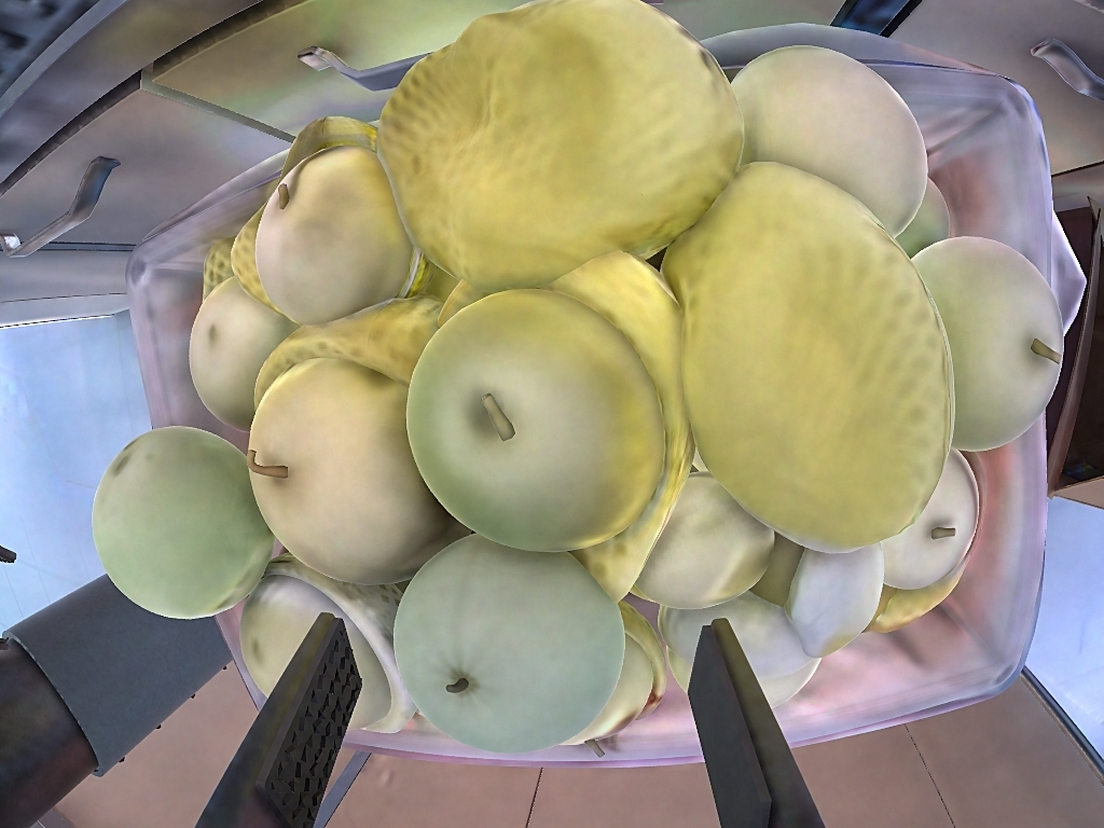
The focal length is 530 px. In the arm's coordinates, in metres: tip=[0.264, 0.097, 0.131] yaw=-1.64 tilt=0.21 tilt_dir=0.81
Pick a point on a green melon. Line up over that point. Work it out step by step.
Green melon: pixel (584, 460)
Going straight down, the gripper lands at: (562, 546)
Gap right in the picture ≈ 0.009 m
Gap up in the picture ≈ 0.037 m
Picture right, in the arm's axes = (cos(yaw), sin(yaw)) = (cos(-1.64), sin(-1.64)) = (-0.069, -0.998)
Picture up, in the arm's axes = (-sin(yaw), cos(yaw)) = (0.998, -0.069)
Move = gap right · picture right + gap up · picture up = 0.009 · (-0.069, -0.998) + 0.037 · (0.998, -0.069) = (0.036, -0.012) m
New position = tip + move = (0.264, 0.097) + (0.036, -0.012) = (0.300, 0.085) m
Length of the move = √(0.036² + (-0.012)²) = 0.038 m
Already lined up (within 0.02 m)? 0.038 ≥ 0.02, so no
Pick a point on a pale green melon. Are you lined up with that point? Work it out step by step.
Pale green melon: pixel (201, 548)
Going straight down, the gripper lands at: (562, 546)
Gap right in the picture ≈ -0.156 m
Gap up in the picture ≈ -0.014 m
Picture right, in the arm's axes = (cos(yaw), sin(yaw)) = (cos(-1.64), sin(-1.64)) = (-0.069, -0.998)
Picture up, in the arm's axes = (-sin(yaw), cos(yaw)) = (0.998, -0.069)
Move = gap right · picture right + gap up · picture up = -0.156 · (-0.069, -0.998) + (-0.014) · (0.998, -0.069) = (-0.003, 0.157) m
New position = tip + move = (0.264, 0.097) + (-0.003, 0.157) = (0.261, 0.254) m
Length of the move = √((-0.003)² + 0.157²) = 0.157 m
Lined up (within 0.02 m)? 0.157 ≥ 0.02, so no
